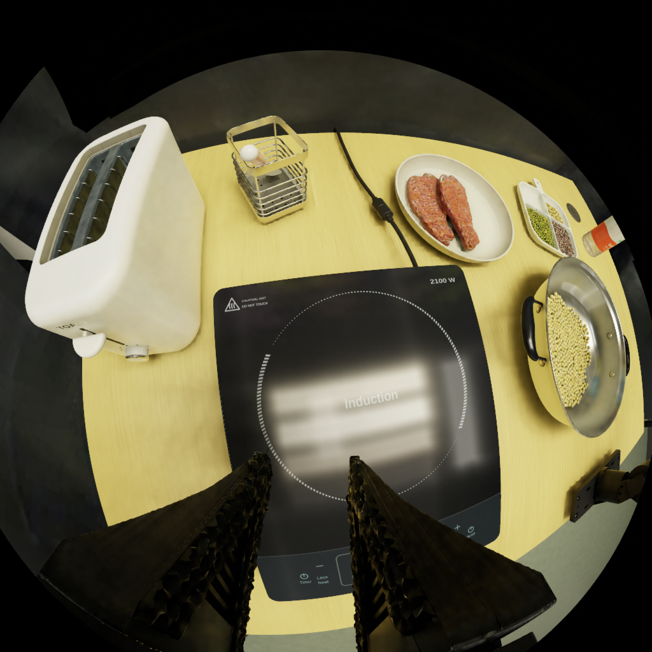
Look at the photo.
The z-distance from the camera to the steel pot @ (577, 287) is 12.4 inches.
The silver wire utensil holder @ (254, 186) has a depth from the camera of 13.1 inches.
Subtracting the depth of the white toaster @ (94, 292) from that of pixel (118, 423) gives 4.9 inches.
